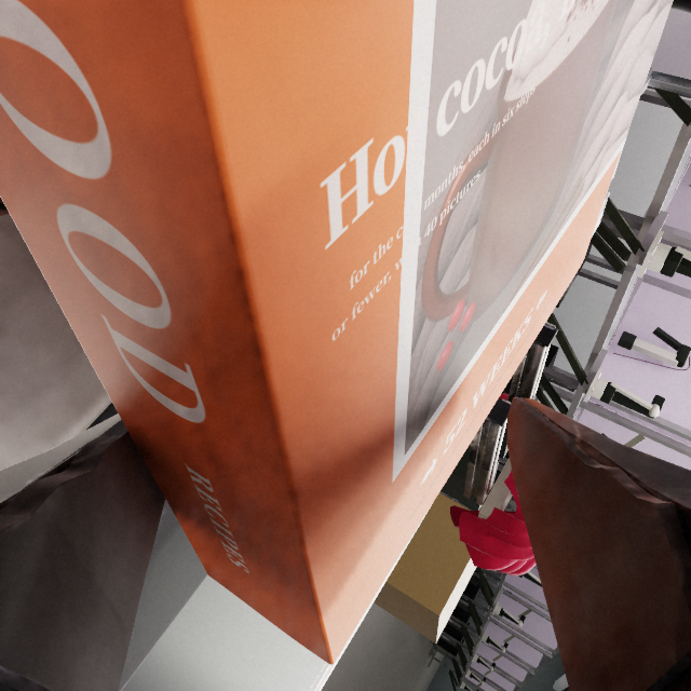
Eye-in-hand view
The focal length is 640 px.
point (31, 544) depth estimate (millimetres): 84
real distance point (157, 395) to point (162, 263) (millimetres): 34
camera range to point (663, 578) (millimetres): 82
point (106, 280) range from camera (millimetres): 73
